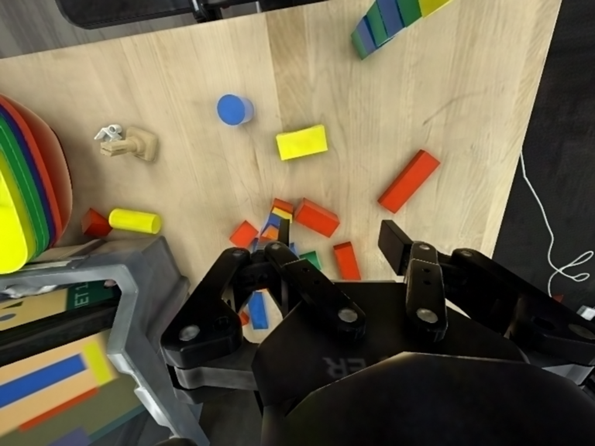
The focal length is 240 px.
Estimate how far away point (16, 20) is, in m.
0.952
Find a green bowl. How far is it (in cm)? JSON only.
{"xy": [20, 156], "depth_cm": 23.3}
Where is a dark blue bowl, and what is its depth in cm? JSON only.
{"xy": [22, 145], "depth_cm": 23.5}
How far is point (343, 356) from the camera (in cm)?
6.8
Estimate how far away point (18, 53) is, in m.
1.001
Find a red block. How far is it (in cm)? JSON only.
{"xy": [404, 186], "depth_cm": 33.2}
